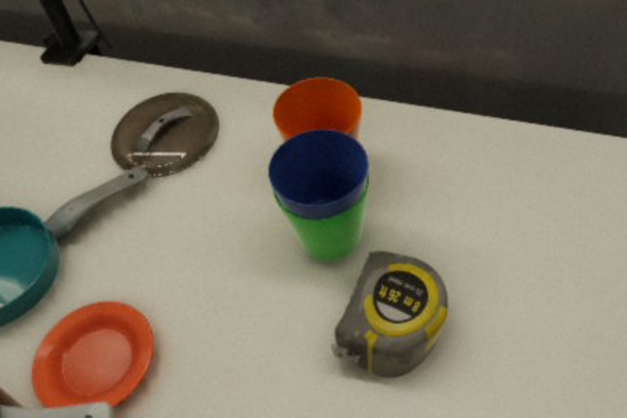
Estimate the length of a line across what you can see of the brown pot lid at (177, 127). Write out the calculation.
True size ≈ 11.3 cm
Edges: (114, 159), (214, 109)
Size in the image = sqrt((214 - 114)^2 + (159 - 109)^2) = 112 px
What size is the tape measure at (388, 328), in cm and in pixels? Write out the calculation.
True size ≈ 9.5 cm
Edges: (369, 372), (420, 260)
Size in the image = sqrt((420 - 369)^2 + (372 - 260)^2) = 123 px
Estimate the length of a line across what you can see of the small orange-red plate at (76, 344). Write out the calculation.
True size ≈ 9.7 cm
Edges: (34, 354), (152, 354)
Size in the image = 152 - 34 = 118 px
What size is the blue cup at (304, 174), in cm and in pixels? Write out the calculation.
True size ≈ 7.8 cm
Edges: (268, 174), (367, 174)
Size in the image = 367 - 268 = 99 px
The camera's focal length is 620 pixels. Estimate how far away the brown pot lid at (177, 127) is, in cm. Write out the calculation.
Distance from the camera = focal length * true size / size in the image = 620 * 11.3 / 112 = 62.6 cm
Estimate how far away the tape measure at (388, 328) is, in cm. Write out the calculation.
Distance from the camera = focal length * true size / size in the image = 620 * 9.5 / 123 = 47.9 cm
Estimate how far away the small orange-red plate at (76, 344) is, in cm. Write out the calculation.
Distance from the camera = focal length * true size / size in the image = 620 * 9.7 / 118 = 51.0 cm
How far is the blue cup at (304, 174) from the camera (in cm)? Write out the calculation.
Distance from the camera = focal length * true size / size in the image = 620 * 7.8 / 99 = 48.8 cm
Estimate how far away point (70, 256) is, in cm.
57.0
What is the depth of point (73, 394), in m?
0.489
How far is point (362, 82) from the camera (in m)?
1.051
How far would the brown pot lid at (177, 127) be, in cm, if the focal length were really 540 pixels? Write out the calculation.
Distance from the camera = focal length * true size / size in the image = 540 * 11.3 / 112 = 54.5 cm
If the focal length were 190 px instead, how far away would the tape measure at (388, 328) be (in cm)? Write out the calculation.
Distance from the camera = focal length * true size / size in the image = 190 * 9.5 / 123 = 14.7 cm
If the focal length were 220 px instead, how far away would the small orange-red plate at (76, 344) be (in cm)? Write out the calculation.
Distance from the camera = focal length * true size / size in the image = 220 * 9.7 / 118 = 18.1 cm
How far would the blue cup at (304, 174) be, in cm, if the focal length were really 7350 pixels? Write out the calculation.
Distance from the camera = focal length * true size / size in the image = 7350 * 7.8 / 99 = 579.1 cm
